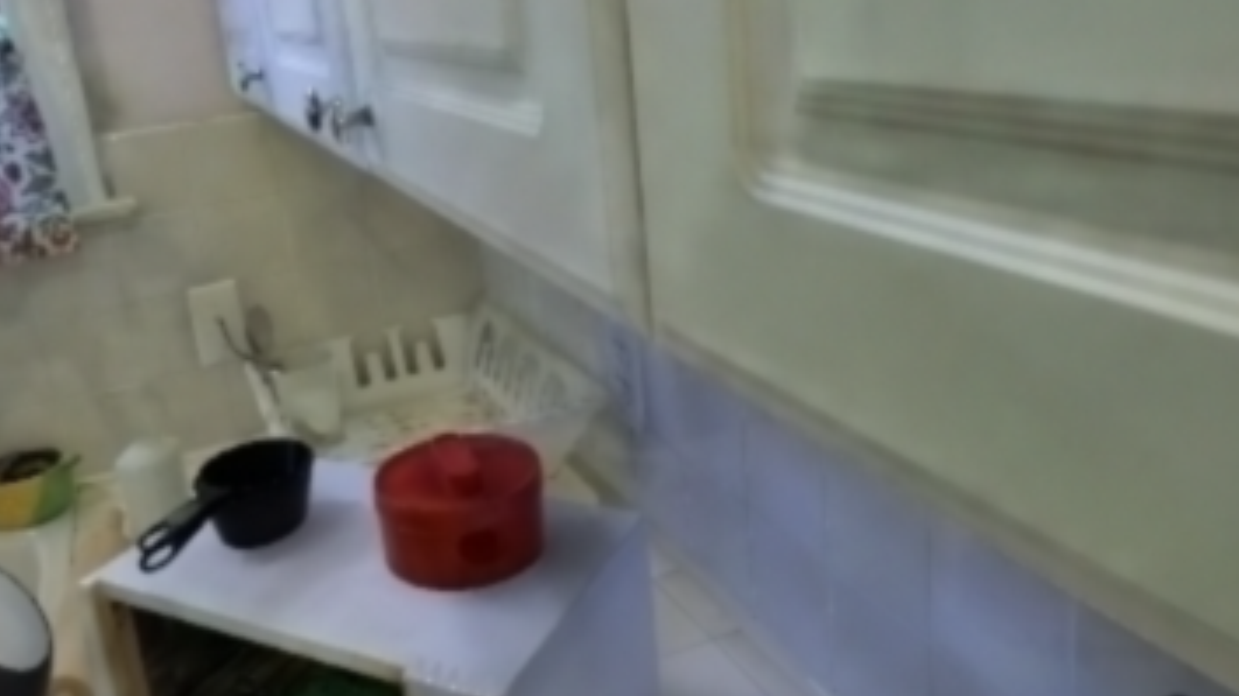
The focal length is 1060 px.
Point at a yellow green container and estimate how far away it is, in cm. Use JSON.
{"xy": [47, 487], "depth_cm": 130.4}
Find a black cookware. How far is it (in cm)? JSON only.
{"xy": [246, 477], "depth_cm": 84.8}
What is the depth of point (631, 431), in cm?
113.8
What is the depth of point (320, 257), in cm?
146.5
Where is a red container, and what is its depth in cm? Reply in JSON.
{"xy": [481, 522], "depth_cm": 69.1}
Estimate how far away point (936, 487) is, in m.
0.211
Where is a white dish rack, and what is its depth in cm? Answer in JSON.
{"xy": [446, 400], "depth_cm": 149.1}
